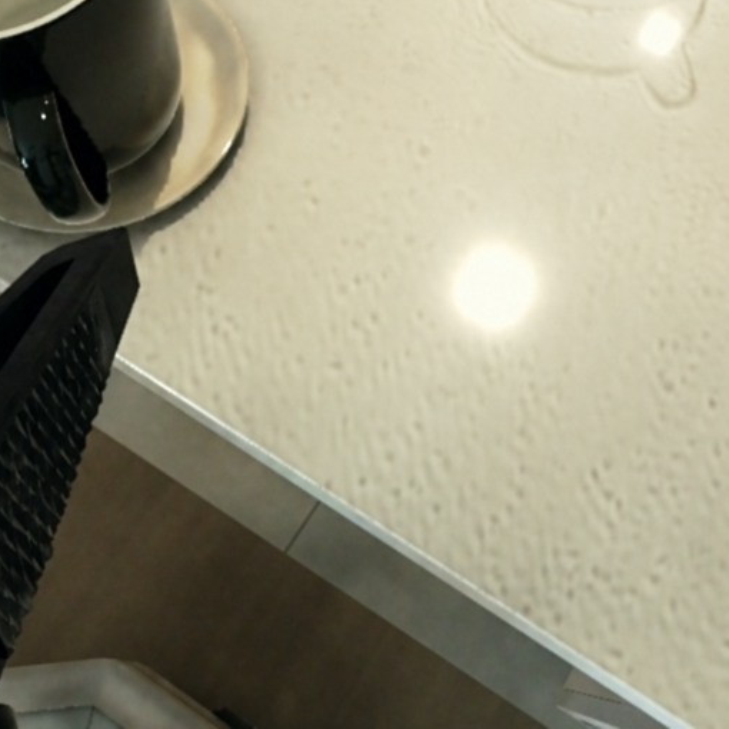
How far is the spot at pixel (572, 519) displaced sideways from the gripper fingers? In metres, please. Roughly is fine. It's 0.03 metres right.
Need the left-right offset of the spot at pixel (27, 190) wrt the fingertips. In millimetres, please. Around 157 millimetres left.
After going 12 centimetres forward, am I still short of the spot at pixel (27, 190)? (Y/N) Y
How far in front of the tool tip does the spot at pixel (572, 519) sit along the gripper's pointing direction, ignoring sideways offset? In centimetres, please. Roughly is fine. 9 centimetres from the fingertips.
